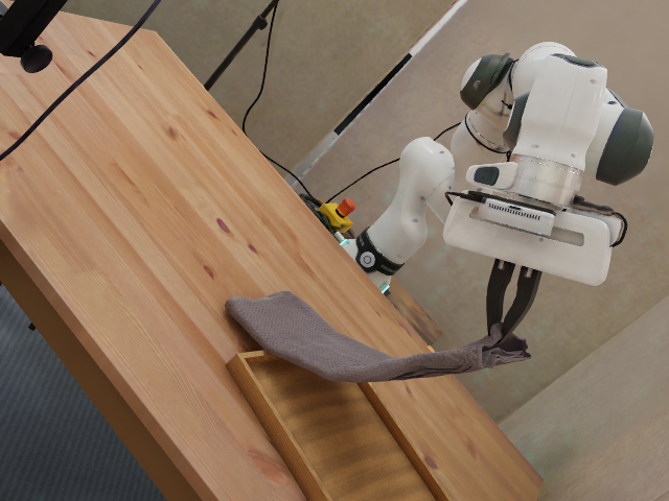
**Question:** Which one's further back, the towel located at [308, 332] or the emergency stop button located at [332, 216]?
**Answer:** The emergency stop button.

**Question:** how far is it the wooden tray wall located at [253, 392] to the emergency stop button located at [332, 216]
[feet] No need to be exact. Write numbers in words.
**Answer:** Three feet.

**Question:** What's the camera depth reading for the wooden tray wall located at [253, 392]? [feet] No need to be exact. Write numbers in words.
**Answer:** Three feet.

